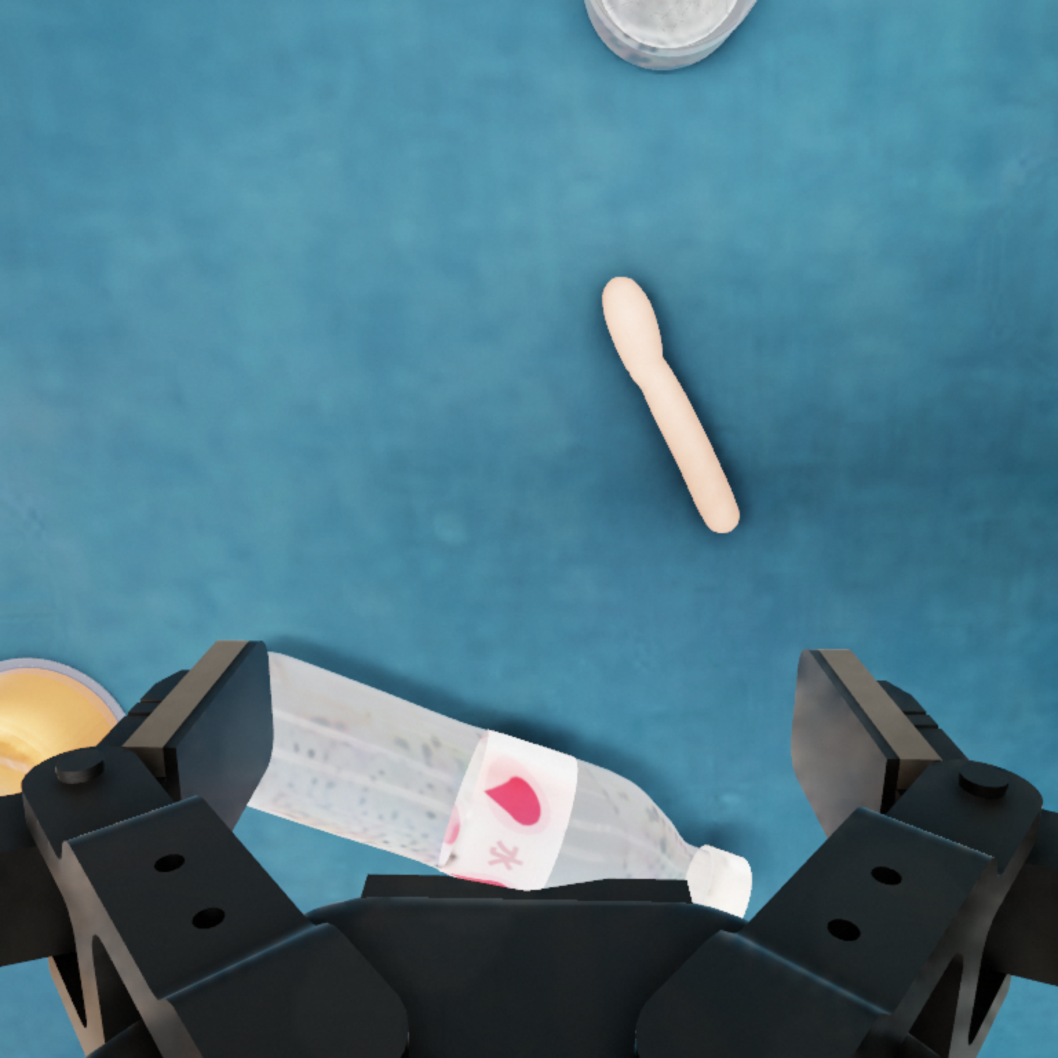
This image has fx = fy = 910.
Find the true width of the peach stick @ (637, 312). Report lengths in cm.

1.7 cm

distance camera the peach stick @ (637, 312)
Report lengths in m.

0.339 m

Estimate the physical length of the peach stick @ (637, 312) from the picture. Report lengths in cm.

5.5 cm

